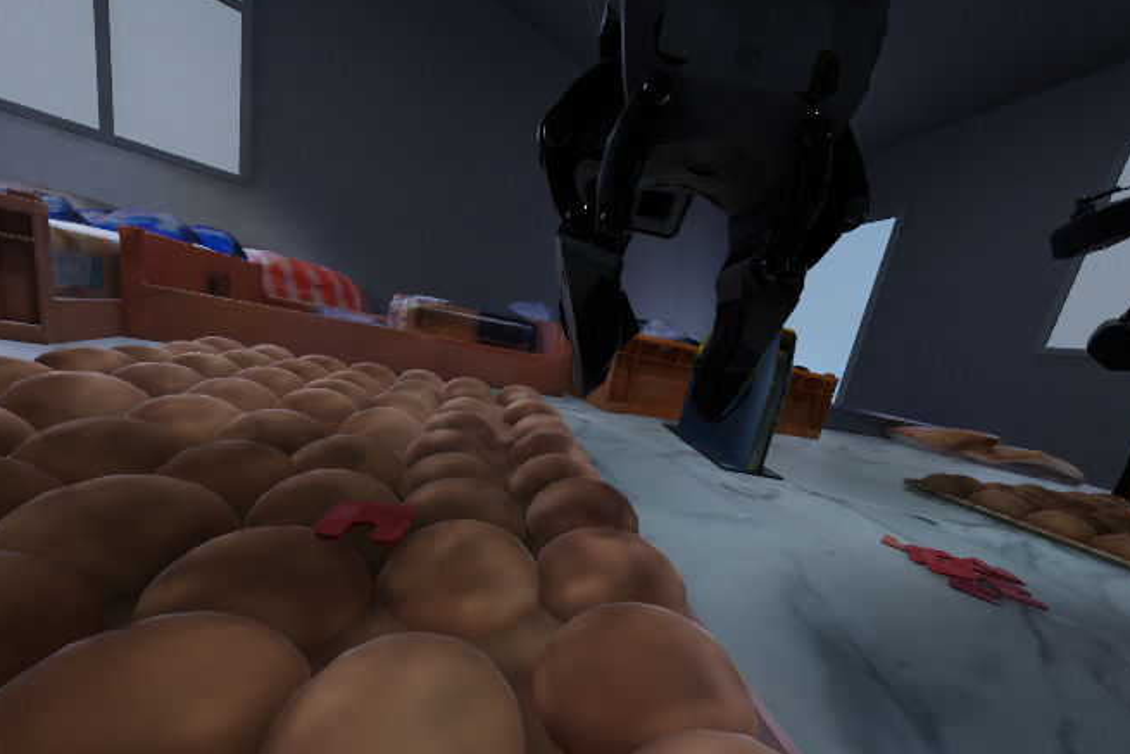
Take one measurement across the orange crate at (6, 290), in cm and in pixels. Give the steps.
True size ≈ 12.5 cm
Opposite edges: (4, 339), (26, 191)
Apparent size = sqrt((26 - 4)^2 + (339 - 191)^2) = 150 px
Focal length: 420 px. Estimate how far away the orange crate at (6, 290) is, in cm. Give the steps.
Distance = focal length * true size / apparent size = 420 * 12.5 / 150 = 35.0 cm
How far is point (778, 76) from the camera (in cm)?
11.2
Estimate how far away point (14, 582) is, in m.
0.082
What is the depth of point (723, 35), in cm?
10.9
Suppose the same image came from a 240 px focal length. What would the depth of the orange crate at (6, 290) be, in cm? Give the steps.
Distance = focal length * true size / apparent size = 240 * 12.5 / 150 = 20.0 cm
